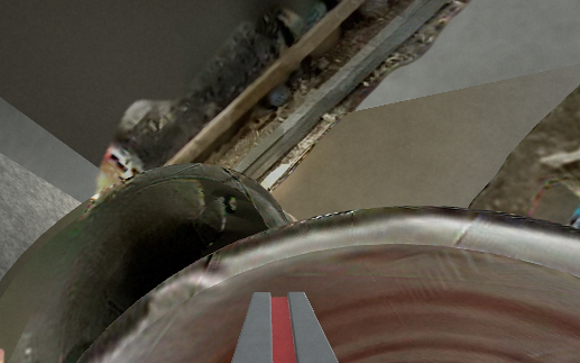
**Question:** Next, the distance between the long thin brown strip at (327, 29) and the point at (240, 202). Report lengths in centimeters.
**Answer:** About 90.1 centimeters apart.

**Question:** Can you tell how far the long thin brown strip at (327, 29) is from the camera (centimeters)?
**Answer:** The long thin brown strip at (327, 29) sits about 148.5 centimeters away.

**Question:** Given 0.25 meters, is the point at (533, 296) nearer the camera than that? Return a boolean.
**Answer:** True

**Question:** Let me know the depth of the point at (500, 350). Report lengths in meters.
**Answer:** 0.160 meters.

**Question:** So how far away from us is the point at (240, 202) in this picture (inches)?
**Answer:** That's 30.9 inches.

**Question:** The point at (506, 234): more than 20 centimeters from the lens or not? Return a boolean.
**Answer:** False

